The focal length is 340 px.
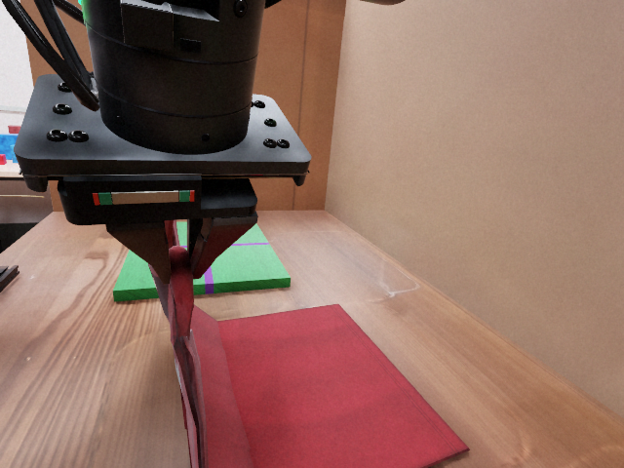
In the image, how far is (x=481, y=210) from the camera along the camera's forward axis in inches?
22.72

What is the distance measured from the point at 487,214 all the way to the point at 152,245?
0.555 m

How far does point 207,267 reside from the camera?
191 millimetres

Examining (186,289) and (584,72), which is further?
(584,72)

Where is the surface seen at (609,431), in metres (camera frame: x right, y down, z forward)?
(0.333, 0.221, 0.376)

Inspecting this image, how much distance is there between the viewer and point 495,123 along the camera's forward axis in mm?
545

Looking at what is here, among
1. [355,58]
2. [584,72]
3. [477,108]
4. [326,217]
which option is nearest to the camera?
[584,72]

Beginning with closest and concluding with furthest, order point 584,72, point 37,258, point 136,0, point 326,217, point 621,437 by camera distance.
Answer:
point 136,0 < point 621,437 < point 584,72 < point 37,258 < point 326,217

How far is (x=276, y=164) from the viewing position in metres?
0.138

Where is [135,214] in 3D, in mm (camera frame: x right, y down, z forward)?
(-67, -7, 127)

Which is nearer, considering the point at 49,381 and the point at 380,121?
the point at 49,381

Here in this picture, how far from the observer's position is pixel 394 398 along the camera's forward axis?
38.7 cm

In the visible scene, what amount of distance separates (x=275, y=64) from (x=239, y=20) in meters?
1.003

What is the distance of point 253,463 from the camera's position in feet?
0.982

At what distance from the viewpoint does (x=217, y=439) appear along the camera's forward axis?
0.287 metres

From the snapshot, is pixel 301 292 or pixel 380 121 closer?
pixel 301 292

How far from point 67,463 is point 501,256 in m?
0.597

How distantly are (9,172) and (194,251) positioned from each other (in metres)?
1.816

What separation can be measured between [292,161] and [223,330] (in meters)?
0.397

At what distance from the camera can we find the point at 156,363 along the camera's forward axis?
1.359 ft

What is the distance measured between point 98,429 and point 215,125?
0.348 metres

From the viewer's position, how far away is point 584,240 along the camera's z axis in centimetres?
42.9

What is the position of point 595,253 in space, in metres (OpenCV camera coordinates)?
(0.352, 0.024, 0.418)
